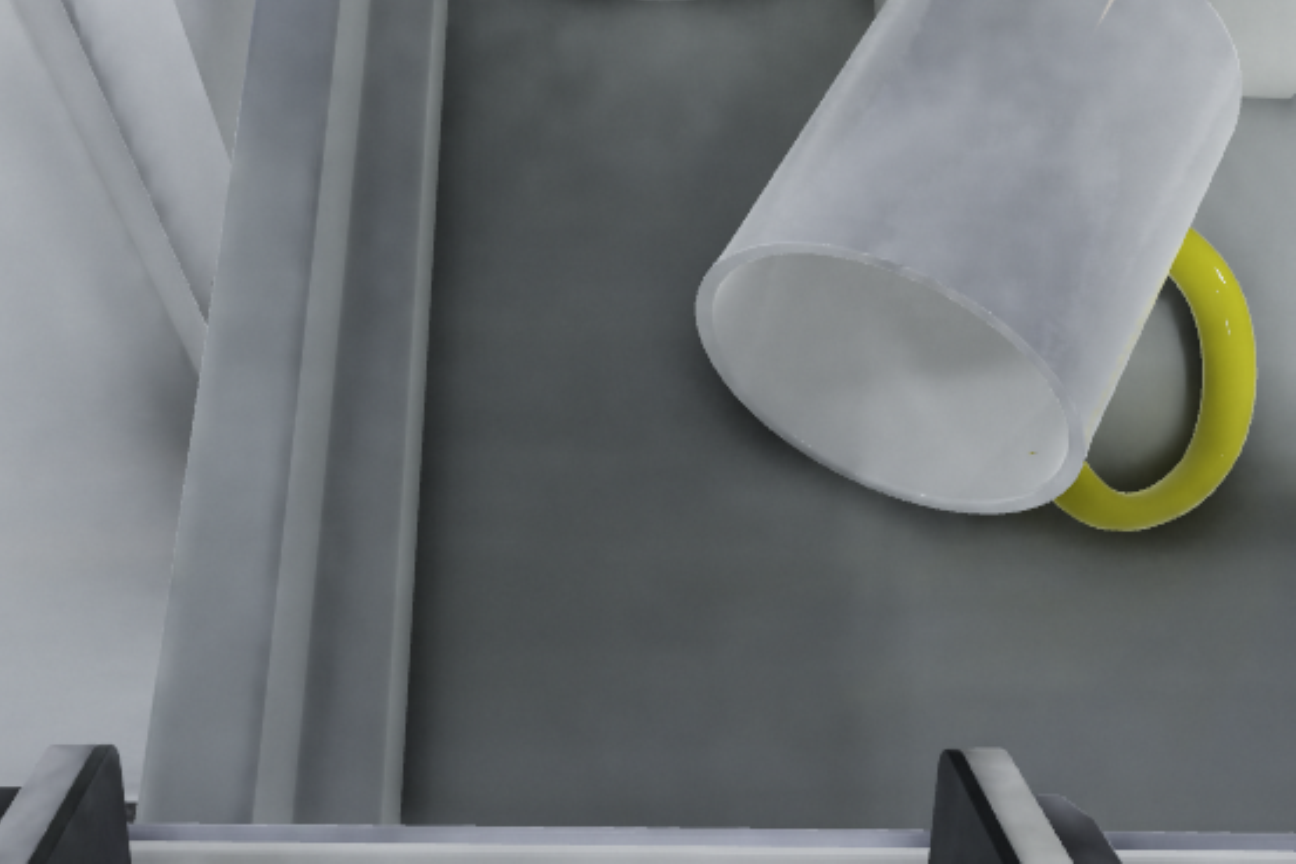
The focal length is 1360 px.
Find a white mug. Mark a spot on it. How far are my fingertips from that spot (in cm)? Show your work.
Where the fingertips would meet: at (529, 752), depth ≈ 15.8 cm
White mug: at (985, 202), depth ≈ 24.5 cm
Ahead = object depth - fingertip depth = 24.5 - 15.8 = 8.7 cm
Right of the fingertips ≈ 8.1 cm
Down from the fingertips ≈ -7.6 cm
Total distance = sqrt(ahead^2 + right^2 + down^2) = sqrt(8.7^2 + 8.1^2 + (-7.6)^2) = 14.1 cm
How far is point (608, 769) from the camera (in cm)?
27.9
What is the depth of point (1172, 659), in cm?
28.9
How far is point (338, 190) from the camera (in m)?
0.286
